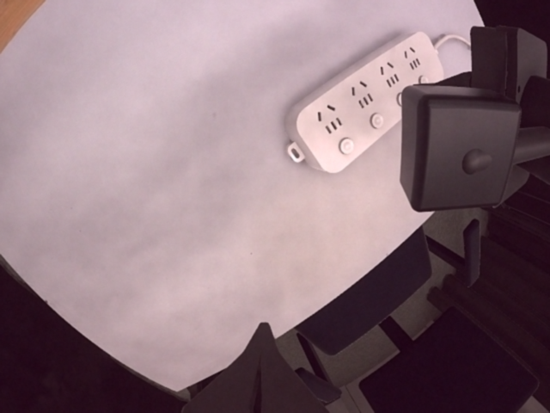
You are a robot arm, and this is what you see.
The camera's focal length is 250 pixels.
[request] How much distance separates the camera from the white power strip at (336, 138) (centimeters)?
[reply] Looks like 20.7 cm.
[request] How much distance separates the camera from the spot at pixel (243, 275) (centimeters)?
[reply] Looks like 26.5 cm.
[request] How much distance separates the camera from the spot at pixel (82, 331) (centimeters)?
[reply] Looks like 23.2 cm.
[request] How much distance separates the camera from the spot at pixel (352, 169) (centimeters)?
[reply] Looks like 25.7 cm.
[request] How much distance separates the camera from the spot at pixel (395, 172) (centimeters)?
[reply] Looks like 27.5 cm.
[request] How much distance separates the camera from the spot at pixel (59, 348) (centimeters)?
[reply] Looks like 70.9 cm.
